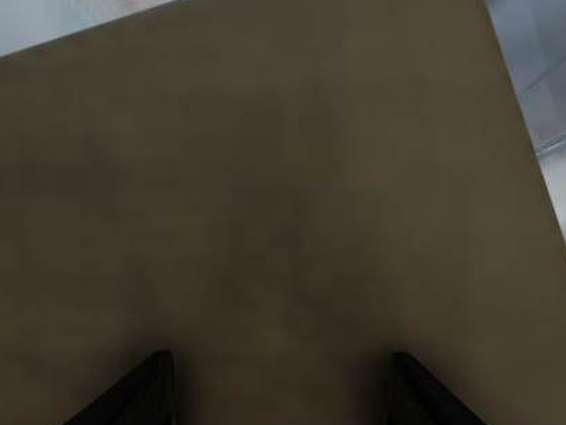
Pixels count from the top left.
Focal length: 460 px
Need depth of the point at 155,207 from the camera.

about 99 millimetres

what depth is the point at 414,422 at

about 73 millimetres

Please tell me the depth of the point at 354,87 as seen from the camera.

about 97 millimetres

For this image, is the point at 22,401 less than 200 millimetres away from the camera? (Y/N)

Y

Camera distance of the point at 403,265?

about 96 millimetres

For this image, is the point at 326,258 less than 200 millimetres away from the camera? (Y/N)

Y

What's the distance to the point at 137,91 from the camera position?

about 99 millimetres

